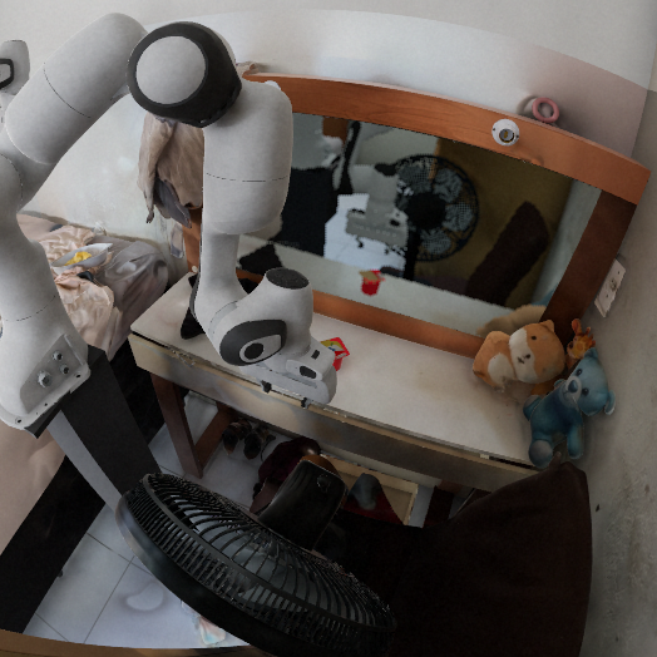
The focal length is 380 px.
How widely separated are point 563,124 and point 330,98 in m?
0.49

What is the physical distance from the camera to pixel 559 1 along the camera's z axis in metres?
0.46

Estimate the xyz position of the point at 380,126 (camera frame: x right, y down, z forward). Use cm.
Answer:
(10.0, -40.3, 68.6)

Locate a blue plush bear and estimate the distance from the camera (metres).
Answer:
(564,406), 0.667 metres

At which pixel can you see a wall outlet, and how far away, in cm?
(606, 299), 66.2 cm

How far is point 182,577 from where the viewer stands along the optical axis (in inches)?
11.65

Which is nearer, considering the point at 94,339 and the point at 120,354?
the point at 94,339

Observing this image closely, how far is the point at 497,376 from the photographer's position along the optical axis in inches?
32.78

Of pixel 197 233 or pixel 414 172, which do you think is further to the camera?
pixel 197 233

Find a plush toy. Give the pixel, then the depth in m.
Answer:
(495, 366), 0.835 m

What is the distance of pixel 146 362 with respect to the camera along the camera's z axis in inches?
39.12

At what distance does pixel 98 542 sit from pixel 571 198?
1.84 m

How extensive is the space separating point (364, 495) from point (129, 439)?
72.0 cm

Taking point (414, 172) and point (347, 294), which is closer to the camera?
point (414, 172)

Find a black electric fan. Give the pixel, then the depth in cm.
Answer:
(297,581), 32.6 cm

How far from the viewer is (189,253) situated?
1102 mm

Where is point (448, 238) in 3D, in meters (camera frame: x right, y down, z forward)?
(0.257, -0.195, 0.786)

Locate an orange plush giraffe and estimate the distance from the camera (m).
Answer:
(571, 357), 0.767 m

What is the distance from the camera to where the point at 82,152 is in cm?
117.3

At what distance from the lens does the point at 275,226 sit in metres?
0.93

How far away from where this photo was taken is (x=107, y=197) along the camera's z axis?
125.2cm

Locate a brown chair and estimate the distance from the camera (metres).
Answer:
[515,598], 0.418 metres

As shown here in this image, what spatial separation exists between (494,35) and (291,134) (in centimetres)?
54.6
